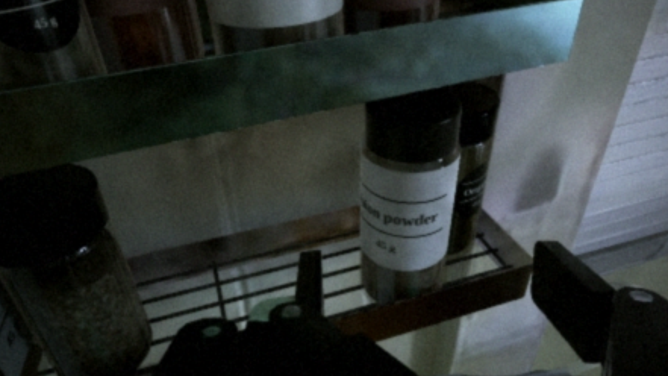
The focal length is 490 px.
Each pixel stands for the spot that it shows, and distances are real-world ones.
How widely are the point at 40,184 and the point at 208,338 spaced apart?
119 mm

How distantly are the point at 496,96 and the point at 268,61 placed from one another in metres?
0.130

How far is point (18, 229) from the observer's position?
0.163 m

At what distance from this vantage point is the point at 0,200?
0.177m

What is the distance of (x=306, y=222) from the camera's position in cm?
28.8

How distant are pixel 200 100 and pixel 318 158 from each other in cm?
12.4

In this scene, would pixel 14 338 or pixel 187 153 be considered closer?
pixel 14 338

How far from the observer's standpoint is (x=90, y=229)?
0.179 m

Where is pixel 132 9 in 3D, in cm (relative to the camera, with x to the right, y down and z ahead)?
(-6.5, -5.7, 15.8)

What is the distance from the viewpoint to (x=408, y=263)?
223 mm

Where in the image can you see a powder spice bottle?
(394, 256)

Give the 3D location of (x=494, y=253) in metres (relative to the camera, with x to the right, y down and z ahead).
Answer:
(0.091, 0.037, 0.279)

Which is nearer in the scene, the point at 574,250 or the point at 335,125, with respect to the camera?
the point at 335,125

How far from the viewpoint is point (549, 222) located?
0.329 metres

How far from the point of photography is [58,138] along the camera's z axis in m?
0.142

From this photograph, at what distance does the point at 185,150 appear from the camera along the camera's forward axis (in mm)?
243

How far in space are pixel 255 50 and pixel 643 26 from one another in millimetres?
224
